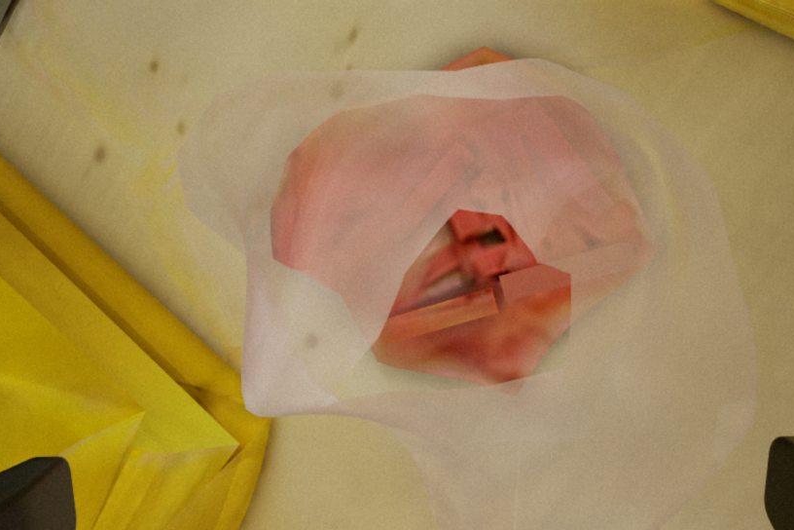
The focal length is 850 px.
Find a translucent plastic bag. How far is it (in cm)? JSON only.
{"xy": [599, 170], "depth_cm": 28.8}
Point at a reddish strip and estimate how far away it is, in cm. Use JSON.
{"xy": [455, 309], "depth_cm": 32.8}
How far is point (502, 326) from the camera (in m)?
0.327
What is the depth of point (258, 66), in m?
0.393
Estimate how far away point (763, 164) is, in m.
0.291
